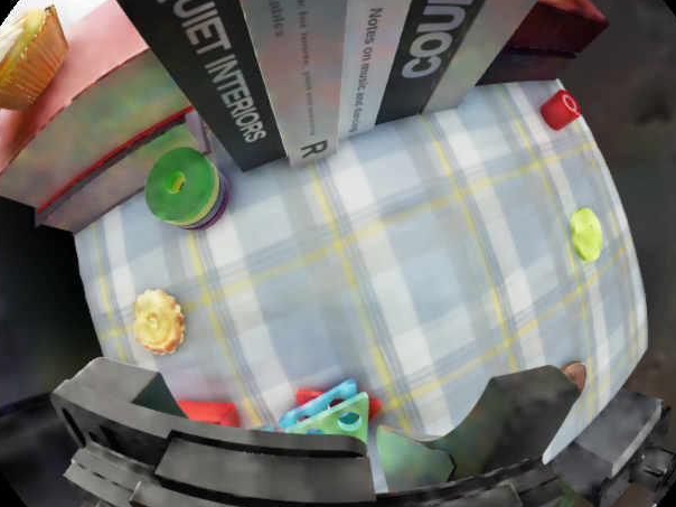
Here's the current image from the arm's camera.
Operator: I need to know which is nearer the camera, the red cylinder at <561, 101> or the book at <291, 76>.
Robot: the book
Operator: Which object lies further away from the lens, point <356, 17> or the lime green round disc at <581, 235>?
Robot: the lime green round disc at <581, 235>
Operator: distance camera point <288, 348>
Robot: approximately 160 millimeters
